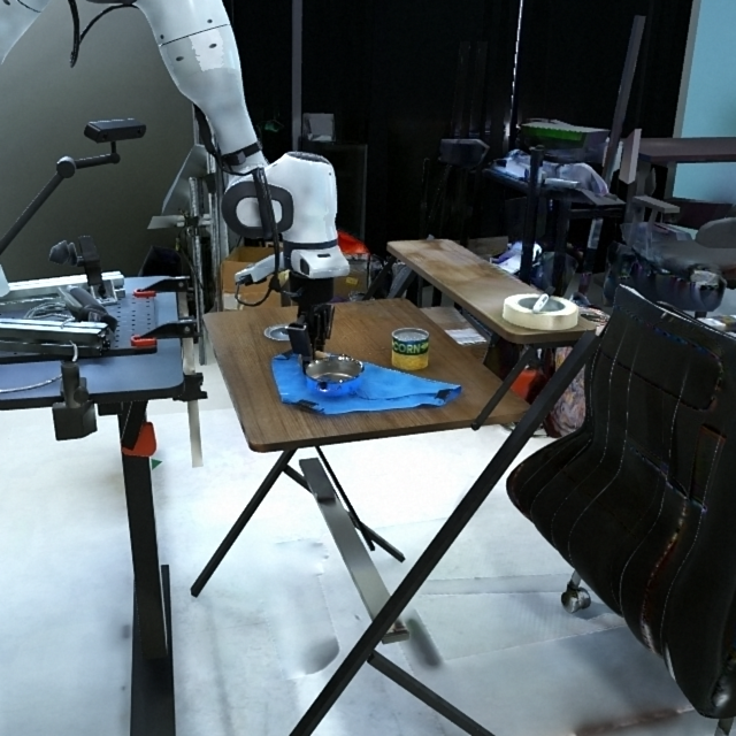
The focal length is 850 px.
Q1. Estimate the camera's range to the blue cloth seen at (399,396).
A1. approx. 4.5 feet

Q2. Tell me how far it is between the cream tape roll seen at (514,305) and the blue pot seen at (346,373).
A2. approx. 1.0 feet

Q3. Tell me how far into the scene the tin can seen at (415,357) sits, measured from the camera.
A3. approx. 4.8 feet

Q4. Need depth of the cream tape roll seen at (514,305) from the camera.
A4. approx. 4.3 feet

